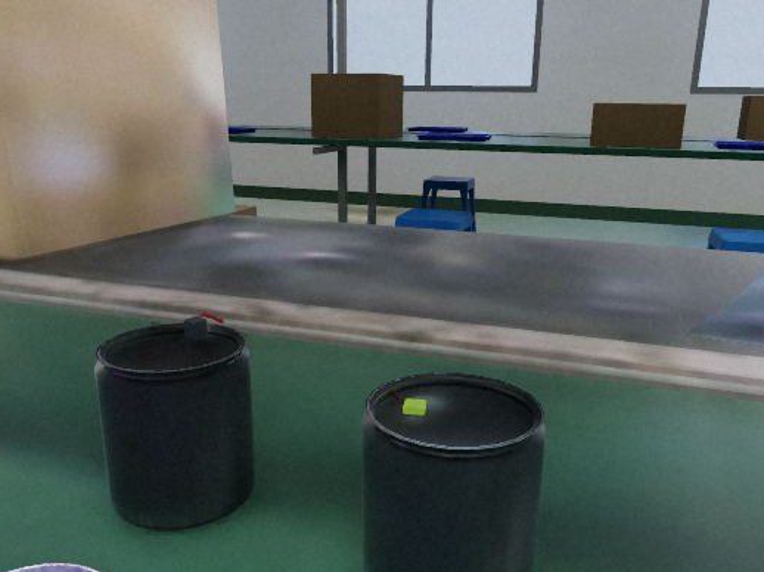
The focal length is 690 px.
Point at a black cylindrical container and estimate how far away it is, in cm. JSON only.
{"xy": [146, 406], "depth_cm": 28.3}
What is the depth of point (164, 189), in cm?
97.7
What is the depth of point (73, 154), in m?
0.830
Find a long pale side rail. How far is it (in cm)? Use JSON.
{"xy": [134, 300], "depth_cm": 62.4}
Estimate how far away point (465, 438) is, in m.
0.237
